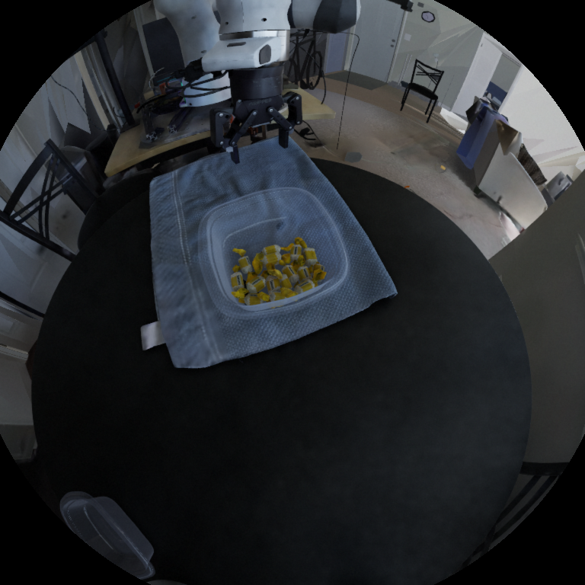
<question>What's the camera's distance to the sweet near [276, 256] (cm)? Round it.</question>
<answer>29</answer>
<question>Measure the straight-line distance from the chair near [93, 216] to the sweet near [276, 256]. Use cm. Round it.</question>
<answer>104</answer>
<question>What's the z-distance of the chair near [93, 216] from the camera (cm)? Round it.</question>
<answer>71</answer>
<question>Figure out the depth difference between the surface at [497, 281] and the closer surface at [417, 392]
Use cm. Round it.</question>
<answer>7</answer>
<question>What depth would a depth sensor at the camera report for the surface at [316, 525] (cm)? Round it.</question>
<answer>18</answer>
